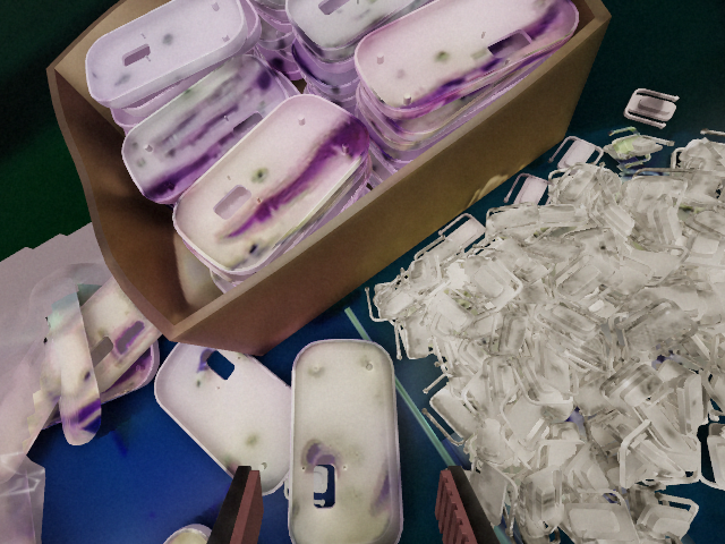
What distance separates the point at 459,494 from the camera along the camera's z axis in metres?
0.098

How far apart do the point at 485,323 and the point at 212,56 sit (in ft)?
0.587

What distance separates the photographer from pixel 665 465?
12.1 cm

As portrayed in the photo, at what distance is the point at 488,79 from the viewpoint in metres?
0.133

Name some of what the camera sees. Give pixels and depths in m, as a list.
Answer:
- loose white clip (580, 147): 0.176 m
- loose plastic shell (354, 432): 0.147 m

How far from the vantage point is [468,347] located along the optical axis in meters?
0.144

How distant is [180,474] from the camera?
6.05 inches

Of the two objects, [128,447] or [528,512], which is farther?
[128,447]

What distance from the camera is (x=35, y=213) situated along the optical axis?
0.654 ft

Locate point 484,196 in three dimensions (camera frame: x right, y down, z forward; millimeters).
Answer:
(64, -41, 179)

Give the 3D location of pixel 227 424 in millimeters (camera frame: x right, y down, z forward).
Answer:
(-70, 77, 156)

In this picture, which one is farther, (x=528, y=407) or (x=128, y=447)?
(x=128, y=447)

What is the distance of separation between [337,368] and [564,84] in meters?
0.163

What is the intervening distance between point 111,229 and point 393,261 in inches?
5.30

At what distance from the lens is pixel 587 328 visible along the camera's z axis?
0.433 feet

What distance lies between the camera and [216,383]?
0.533 ft

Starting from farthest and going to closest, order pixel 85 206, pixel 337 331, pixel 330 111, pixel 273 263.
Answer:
pixel 85 206
pixel 337 331
pixel 330 111
pixel 273 263

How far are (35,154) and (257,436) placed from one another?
0.858ft
